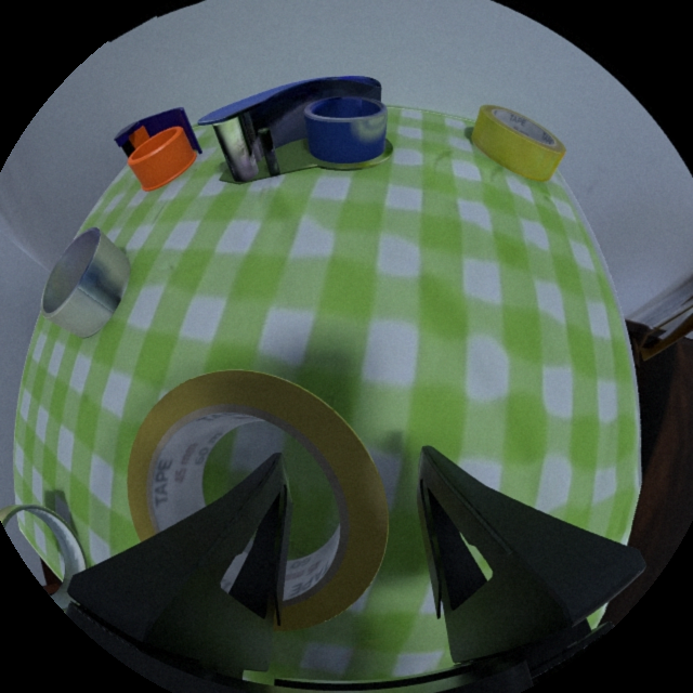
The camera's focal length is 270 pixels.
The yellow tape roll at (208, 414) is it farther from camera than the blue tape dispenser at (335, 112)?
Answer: No.
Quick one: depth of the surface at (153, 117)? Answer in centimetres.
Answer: 17.8 centimetres.
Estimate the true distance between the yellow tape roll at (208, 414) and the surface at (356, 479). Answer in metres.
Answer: Somewhere around 0.057 metres.
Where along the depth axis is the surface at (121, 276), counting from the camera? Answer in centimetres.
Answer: About 15.3 centimetres from the camera.
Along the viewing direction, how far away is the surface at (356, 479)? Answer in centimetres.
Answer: Roughly 7.9 centimetres.
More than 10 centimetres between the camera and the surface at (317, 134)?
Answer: Yes.
